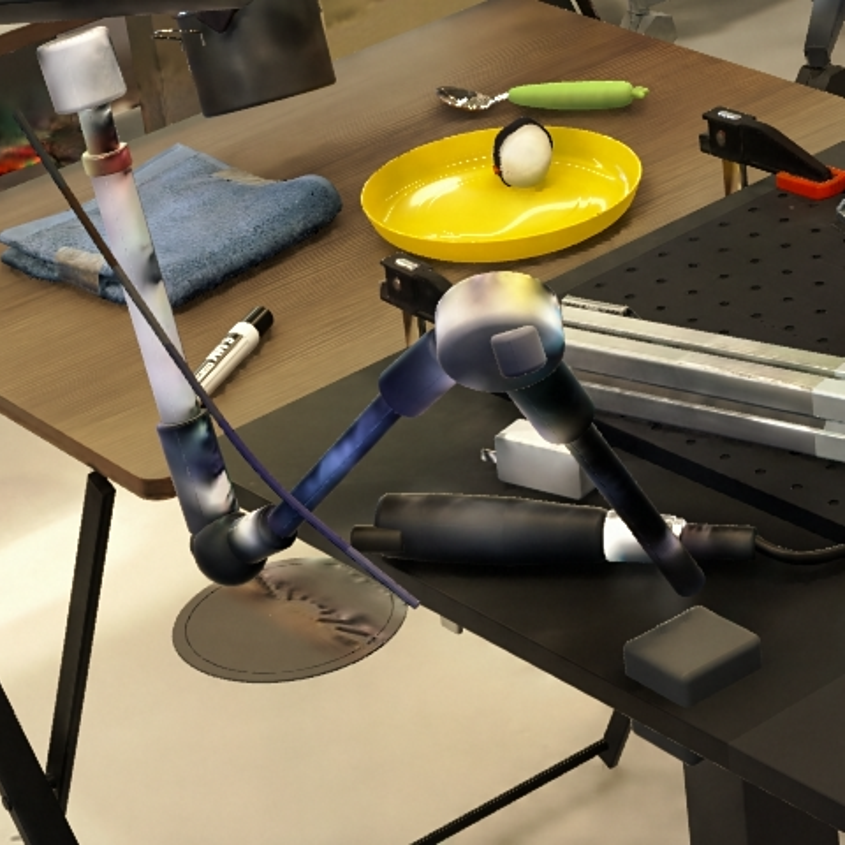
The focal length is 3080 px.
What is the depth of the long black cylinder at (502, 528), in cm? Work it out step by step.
Physical span ≈ 3.4 cm
Edges: (500, 564), (504, 496)
Span in the image = √((504 − 500)² + (564 − 496)²) = 68 px
Depth = focal length × physical span ÷ span in the image = 3080 × 3.4 ÷ 68 = 154.0 cm
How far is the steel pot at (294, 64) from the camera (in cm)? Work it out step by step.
Physical span ≈ 8.8 cm
Edges: (189, 66), (325, 38)
Span in the image = √((325 − 189)² + (66 − 38)²) = 139 px
Depth = focal length × physical span ÷ span in the image = 3080 × 8.8 ÷ 139 = 195.0 cm
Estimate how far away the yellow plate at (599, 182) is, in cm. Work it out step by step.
Physical span ≈ 17.9 cm
Edges: (361, 199), (635, 190)
Span in the image = √((635 − 361)² + (199 − 190)²) = 274 px
Depth = focal length × physical span ÷ span in the image = 3080 × 17.9 ÷ 274 = 201.2 cm
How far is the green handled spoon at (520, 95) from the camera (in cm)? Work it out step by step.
Physical span ≈ 15.1 cm
Edges: (438, 97), (647, 94)
Span in the image = √((647 − 438)² + (97 − 94)²) = 209 px
Depth = focal length × physical span ÷ span in the image = 3080 × 15.1 ÷ 209 = 222.5 cm
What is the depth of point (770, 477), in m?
1.57
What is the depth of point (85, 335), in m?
1.94
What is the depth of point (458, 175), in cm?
207.3
